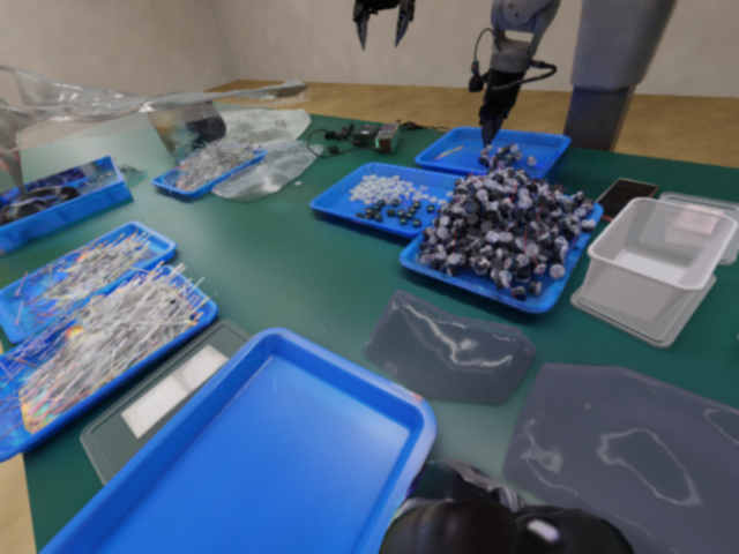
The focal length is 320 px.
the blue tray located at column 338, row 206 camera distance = 0.818 metres
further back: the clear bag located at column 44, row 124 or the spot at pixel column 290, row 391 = the clear bag located at column 44, row 124
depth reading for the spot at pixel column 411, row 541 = 0.214 metres
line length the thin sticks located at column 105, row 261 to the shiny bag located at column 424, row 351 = 0.774 metres
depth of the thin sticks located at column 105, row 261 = 0.761 metres
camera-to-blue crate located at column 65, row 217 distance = 0.966 metres
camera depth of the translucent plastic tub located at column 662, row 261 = 0.516 metres
